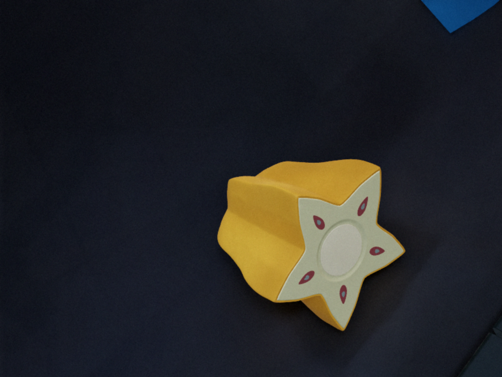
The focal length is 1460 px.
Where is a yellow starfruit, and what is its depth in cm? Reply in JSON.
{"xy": [294, 239], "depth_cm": 43.1}
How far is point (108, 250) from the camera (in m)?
0.502
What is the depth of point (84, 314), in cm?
49.4
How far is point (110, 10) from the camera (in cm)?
55.5
